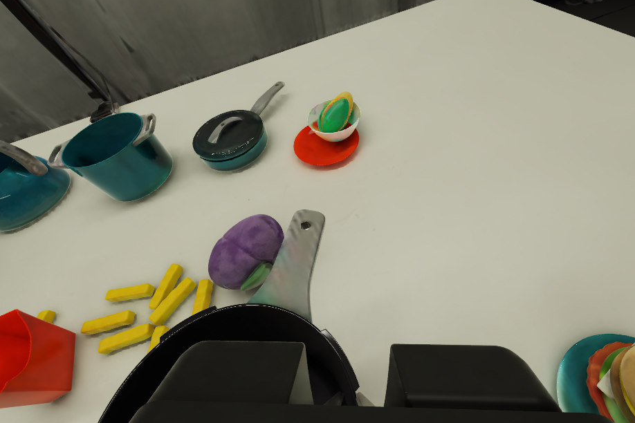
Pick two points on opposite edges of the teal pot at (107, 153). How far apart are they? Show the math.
Physical span ≈ 13.1 cm
Edge pixels: (94, 122), (125, 201)
Apparent span = √((125 − 94)² + (201 − 122)²) = 85 px
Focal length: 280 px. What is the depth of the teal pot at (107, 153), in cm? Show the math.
Distance from the camera = focal length × physical span ÷ apparent span = 280 × 13.1 ÷ 85 = 43.2 cm
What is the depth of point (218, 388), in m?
0.038
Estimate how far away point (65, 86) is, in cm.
71.2
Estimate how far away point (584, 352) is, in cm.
22.4
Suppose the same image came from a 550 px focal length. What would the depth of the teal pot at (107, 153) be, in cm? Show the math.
Distance from the camera = focal length × physical span ÷ apparent span = 550 × 13.1 ÷ 85 = 84.8 cm
